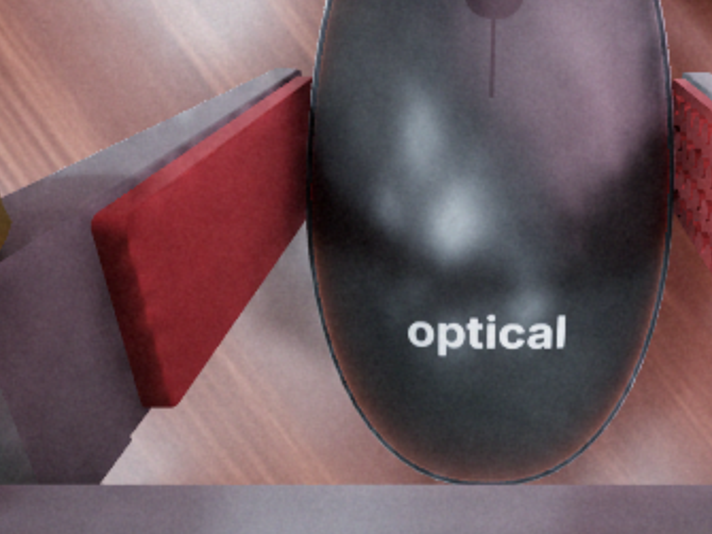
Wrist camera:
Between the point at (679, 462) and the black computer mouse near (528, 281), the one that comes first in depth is the black computer mouse near (528, 281).
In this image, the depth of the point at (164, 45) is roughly 13.4 cm.
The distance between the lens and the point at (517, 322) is 7.8 cm.
